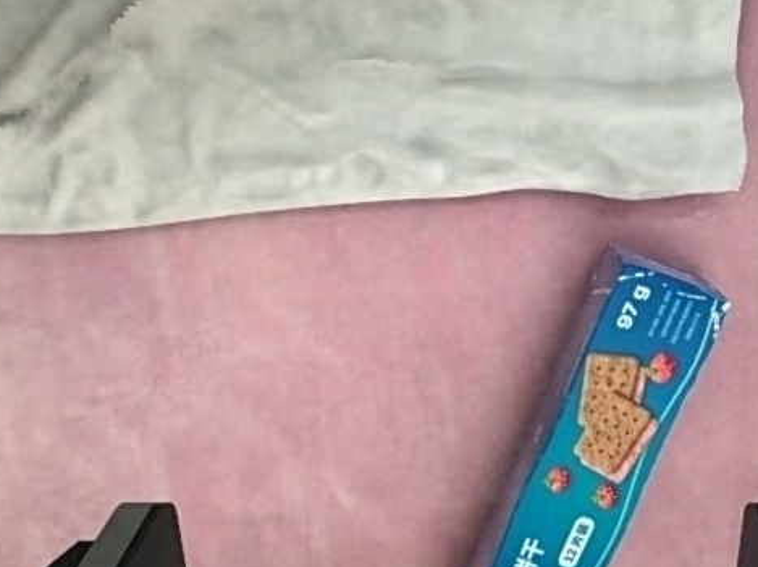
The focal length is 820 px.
The side offset from the fingertips to the blue box at (x=572, y=449) works out to 41 millimetres right.
For the fingertips to be even with the blue box at (x=572, y=449), the arm must advance 206 millimetres.
The remaining forward travel before the fingers are even with the point at (x=112, y=170) is 263 millimetres.
The remaining forward travel before the fingers are even with the point at (x=231, y=173) is 262 millimetres.
You point straight at the point at (x=581, y=566) after moving 46 millimetres right and 192 millimetres down.
